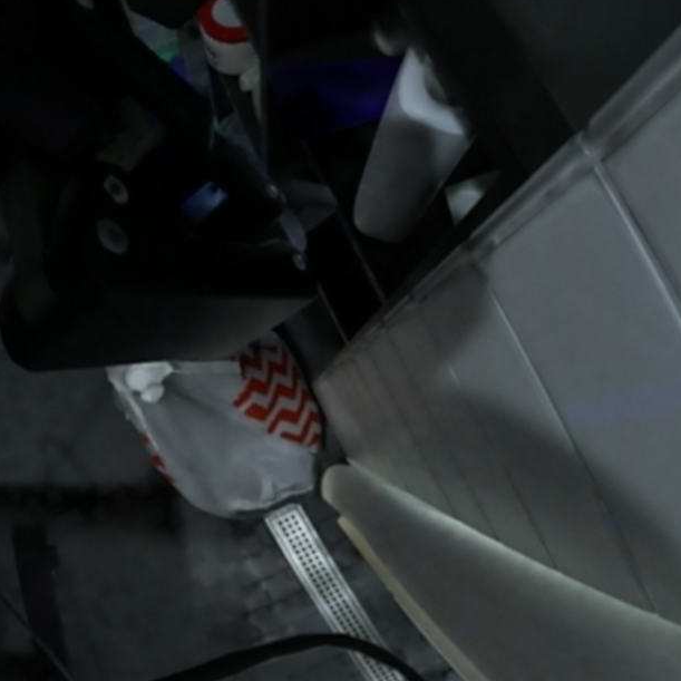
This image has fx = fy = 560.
Query: Distance of the point at (505,421) from the lens? Give it in cm. No need to be exact.
Result: about 21 cm
Query: Please tell me the depth of the point at (548,213) as seen from the camera. Give it in cm. No need to be exact.
Result: about 12 cm
Query: The point at (69,638) vs the point at (535,280): is the first one farther from the camera? Return a boolean.
Result: true
Query: If I'm looking through this camera, how far away is the point at (439,259)? Give it in cm. No need to be exact.
Result: about 29 cm
Query: Can you tell how far the point at (472,327) is from the camera? Give it in cm. No need to be exact.
Result: about 20 cm
Query: So how far away from us is the point at (5,538) in this picture? Give it in cm. No need to be exact.
Result: about 93 cm
